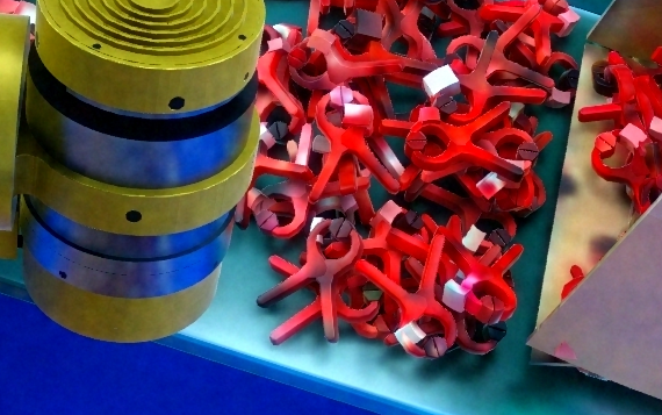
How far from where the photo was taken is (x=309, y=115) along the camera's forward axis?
1.223 meters

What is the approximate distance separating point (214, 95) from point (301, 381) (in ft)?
1.885

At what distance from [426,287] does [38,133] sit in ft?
1.811

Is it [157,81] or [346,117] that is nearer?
[157,81]

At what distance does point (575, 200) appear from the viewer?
121.7cm

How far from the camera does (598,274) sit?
1011mm

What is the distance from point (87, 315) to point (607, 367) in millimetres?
550

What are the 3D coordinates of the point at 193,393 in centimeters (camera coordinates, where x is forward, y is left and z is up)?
(183.2, 16.6, -22.3)

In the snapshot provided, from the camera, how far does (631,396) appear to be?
3.880ft

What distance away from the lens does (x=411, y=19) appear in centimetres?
126.4

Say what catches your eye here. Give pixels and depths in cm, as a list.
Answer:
- red clamp [416,149]: 116.7 cm

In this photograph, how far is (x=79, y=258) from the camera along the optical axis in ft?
2.146

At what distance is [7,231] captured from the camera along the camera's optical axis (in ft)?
2.270

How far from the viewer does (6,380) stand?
1801mm

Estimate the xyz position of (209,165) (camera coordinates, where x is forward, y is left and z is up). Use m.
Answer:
(0.631, 0.050, 0.017)

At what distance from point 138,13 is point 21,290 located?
22.79 inches
